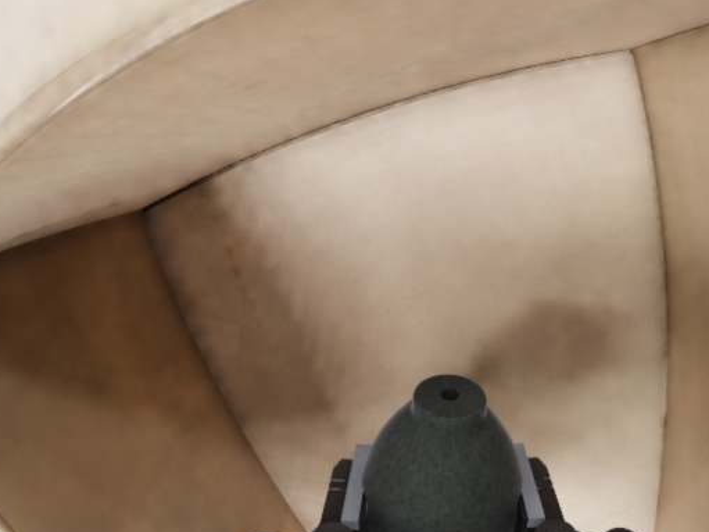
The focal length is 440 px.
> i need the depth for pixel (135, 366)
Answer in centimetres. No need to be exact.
15
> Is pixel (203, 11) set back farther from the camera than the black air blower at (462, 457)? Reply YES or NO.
NO
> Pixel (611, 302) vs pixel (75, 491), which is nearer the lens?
pixel (75, 491)
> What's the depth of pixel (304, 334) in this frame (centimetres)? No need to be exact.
18
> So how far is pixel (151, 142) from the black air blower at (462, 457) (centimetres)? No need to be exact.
10
